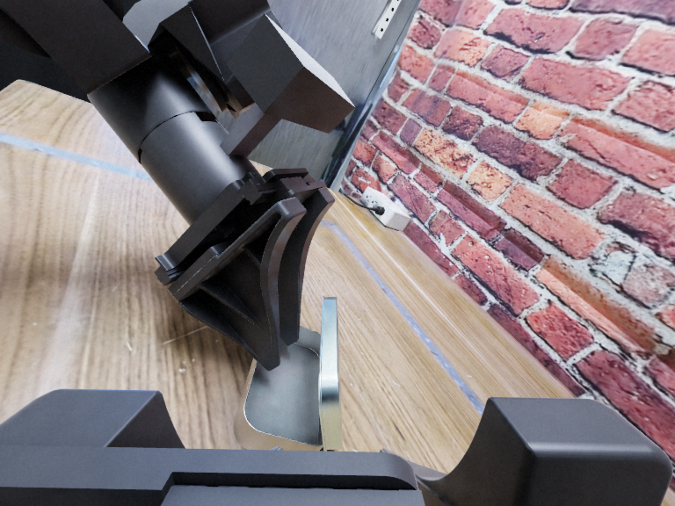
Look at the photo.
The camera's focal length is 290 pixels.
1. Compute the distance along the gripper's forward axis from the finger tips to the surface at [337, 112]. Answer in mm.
about 89 millimeters
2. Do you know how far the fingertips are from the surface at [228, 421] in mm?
about 79 millimeters
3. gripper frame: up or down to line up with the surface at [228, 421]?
down
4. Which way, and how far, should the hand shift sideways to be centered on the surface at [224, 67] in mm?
left by 65 millimeters
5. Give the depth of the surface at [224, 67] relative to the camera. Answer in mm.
about 172 millimeters
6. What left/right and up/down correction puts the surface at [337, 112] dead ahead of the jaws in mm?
right by 3 millimeters, up by 168 millimeters
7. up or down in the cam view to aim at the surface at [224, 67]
up
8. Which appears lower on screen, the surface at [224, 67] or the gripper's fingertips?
the gripper's fingertips
